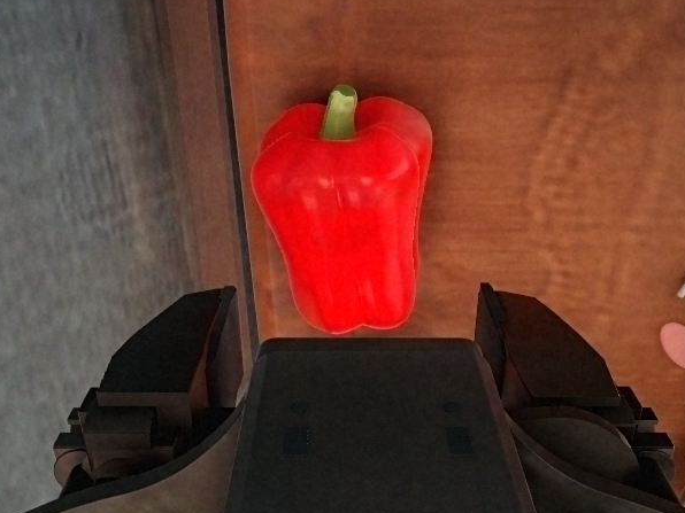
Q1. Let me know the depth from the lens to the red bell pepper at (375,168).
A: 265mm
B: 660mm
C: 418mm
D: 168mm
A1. D

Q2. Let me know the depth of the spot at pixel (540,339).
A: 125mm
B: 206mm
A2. A

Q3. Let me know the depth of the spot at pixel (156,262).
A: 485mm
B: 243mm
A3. B

